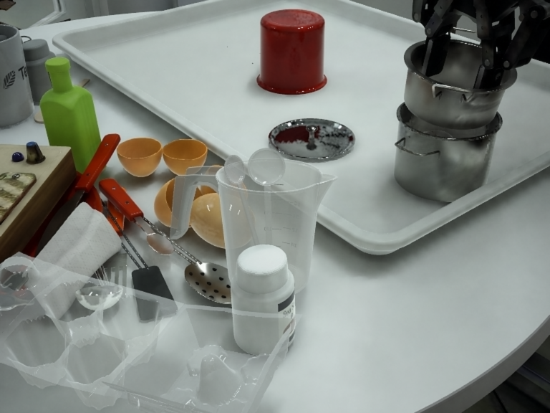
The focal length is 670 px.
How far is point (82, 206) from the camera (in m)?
0.58
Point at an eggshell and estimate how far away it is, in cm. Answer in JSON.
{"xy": [134, 154], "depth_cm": 68.9}
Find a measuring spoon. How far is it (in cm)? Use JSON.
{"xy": [235, 178], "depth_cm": 52.0}
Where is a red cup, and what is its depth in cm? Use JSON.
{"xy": [303, 71], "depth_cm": 82.4}
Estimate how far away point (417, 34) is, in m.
0.97
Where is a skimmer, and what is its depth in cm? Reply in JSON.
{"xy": [216, 279], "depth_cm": 54.1}
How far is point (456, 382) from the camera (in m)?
0.45
